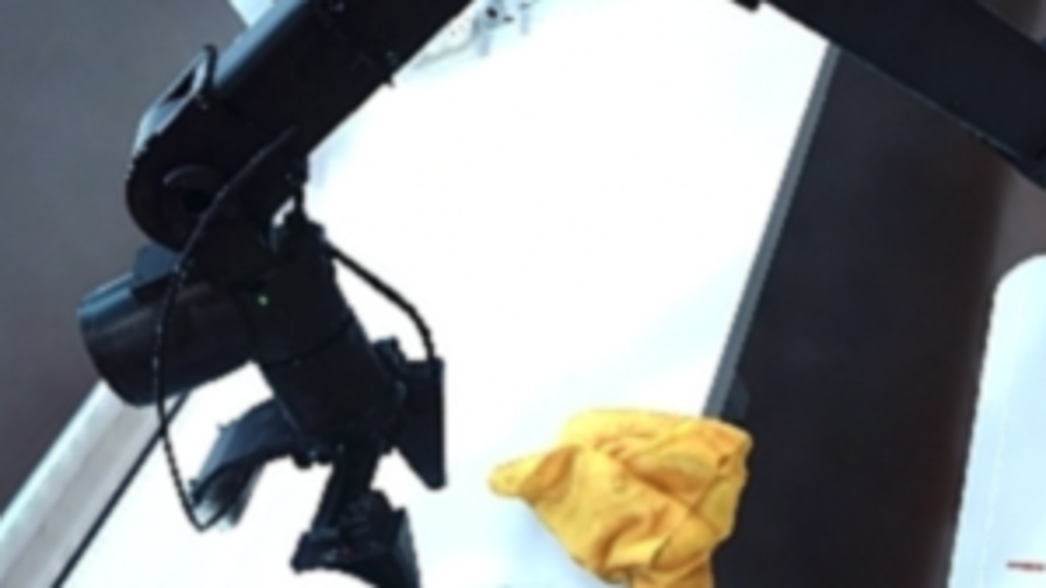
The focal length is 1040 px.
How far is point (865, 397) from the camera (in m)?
1.611
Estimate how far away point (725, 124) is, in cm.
91.5
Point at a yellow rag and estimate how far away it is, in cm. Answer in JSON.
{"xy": [645, 502], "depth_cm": 62.8}
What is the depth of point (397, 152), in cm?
117.2
